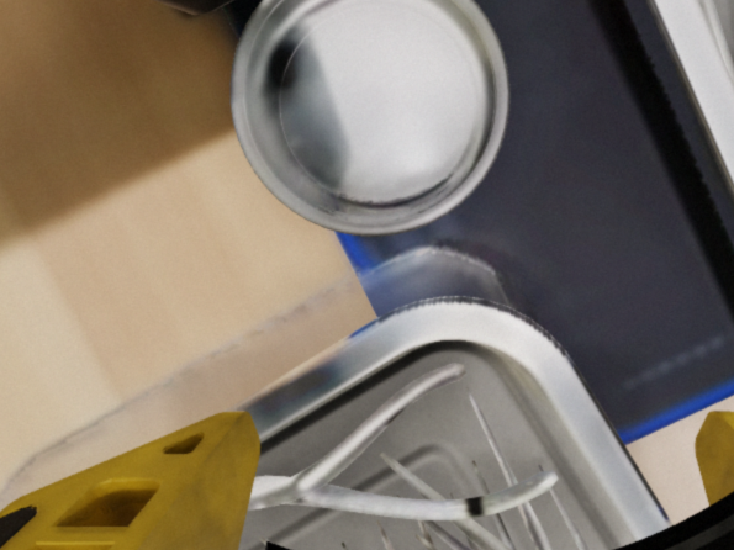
Query: 30 cm — is the silver metal instrument at (275, 491) closer than that to the camera? (Y/N)
Result: Y
Query: 40 cm — is the small round silver dish at (395, 72) closer than that to the camera? (Y/N)
Result: Y
Query: 10 cm — is pixel (383, 291) closer than that to the camera? (Y/N)
Result: N
Query: 32 cm — is pixel (586, 423) closer than that to the camera? (Y/N)
Result: Y
Query: 25 cm — is pixel (637, 347) closer than that to the camera? (Y/N)
Result: Y
Query: 8 cm — is pixel (730, 241) closer than that to the camera? (Y/N)
Result: N
Query: How far away from the viewer does pixel (454, 333) sit? In centimetres, please. Roughly is fine.
Result: 15 cm
Query: How far into the scene is pixel (200, 5), counting from the camera? In centimetres, please. Roughly is fine.
Result: 10 cm
